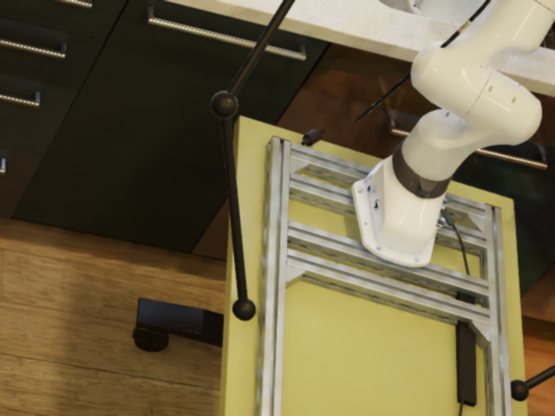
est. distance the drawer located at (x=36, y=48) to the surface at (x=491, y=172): 106 cm
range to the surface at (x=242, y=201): 390 cm
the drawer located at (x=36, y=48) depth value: 401 cm
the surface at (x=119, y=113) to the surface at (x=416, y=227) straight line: 72 cm
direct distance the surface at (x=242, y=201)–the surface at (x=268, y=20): 37 cm
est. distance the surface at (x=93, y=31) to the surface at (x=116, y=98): 21 cm
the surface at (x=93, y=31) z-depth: 402 cm
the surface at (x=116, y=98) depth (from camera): 419 cm
